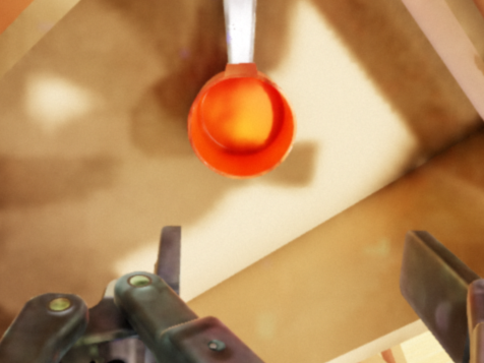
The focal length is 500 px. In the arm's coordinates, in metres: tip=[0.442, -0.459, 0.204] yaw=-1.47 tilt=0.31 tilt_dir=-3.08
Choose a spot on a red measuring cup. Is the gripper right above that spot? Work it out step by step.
Red measuring cup: pixel (233, 119)
Spot straight below the gripper: (254, 87)
Gap right in the image ≈ -0.011 m
Gap up in the image ≈ -0.018 m
Image right, in the arm's axes = (cos(yaw), sin(yaw)) = (cos(-1.47), sin(-1.47)) = (0.101, -0.995)
Image up, in the arm's axes = (-sin(yaw), cos(yaw)) = (0.995, 0.101)
Move = gap right * image right + gap up * image up = -0.011 * (0.101, -0.995) + (-0.018) * (0.995, 0.101) = (-0.019, 0.009) m
Goal = tip + move = (0.442, -0.459) + (-0.019, 0.009) = (0.423, -0.450) m
Length of the move = sqrt((-0.019)^2 + 0.009^2) = 0.021 m
Lined up (within 0.02 m)? 0.021 >= 0.02, so no
